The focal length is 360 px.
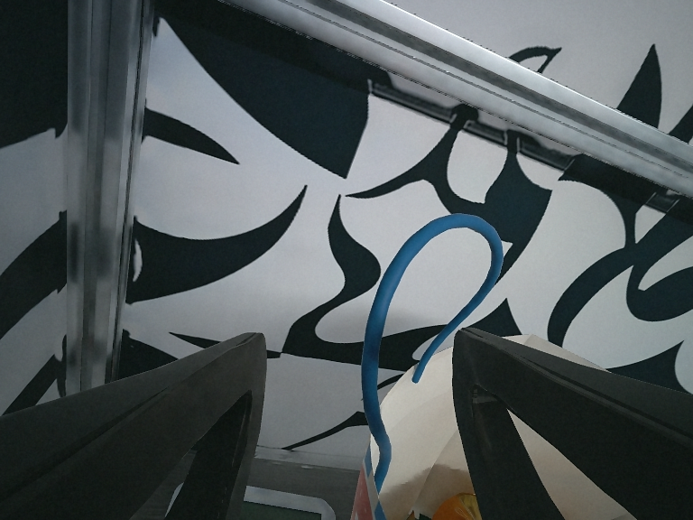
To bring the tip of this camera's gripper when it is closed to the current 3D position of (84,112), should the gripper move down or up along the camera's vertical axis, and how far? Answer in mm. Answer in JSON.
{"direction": "up", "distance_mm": 107}

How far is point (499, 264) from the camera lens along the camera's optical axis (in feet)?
0.406

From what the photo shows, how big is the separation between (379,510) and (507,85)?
23.8 cm

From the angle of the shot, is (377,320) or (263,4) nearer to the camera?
(377,320)

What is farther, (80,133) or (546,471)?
(546,471)

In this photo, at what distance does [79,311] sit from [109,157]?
0.414 feet

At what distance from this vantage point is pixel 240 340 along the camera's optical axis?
0.245 ft

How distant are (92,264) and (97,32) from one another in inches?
5.94

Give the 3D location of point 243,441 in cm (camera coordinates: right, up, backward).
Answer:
(-2.1, -3.7, -7.2)

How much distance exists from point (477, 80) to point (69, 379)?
0.388 meters

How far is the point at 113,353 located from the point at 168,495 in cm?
13.5

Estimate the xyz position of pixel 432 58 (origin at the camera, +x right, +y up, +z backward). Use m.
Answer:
(0.051, 0.120, -0.212)

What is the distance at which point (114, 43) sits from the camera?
0.186 meters

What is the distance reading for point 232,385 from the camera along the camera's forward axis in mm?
65

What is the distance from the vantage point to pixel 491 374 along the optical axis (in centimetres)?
6.4

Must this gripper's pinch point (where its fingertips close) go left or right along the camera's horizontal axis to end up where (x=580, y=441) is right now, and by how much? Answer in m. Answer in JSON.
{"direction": "right", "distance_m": 0.025}

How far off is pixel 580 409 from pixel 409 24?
21.2 centimetres

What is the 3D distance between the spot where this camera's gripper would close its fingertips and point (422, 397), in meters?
0.147

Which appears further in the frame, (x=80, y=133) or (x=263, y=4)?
(x=80, y=133)

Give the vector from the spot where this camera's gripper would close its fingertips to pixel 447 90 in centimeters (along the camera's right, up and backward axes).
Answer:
(5.8, 12.5, -12.5)

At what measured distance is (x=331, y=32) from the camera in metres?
0.192

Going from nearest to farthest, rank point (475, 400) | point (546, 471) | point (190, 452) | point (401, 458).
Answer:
point (475, 400) → point (401, 458) → point (546, 471) → point (190, 452)

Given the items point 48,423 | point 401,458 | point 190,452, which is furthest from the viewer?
point 190,452

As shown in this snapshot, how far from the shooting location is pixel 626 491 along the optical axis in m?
0.035

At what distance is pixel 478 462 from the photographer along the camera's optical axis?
69 millimetres

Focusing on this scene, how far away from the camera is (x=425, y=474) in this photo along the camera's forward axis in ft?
1.018

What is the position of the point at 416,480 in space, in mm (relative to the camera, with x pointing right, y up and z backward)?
(58, -183, -295)
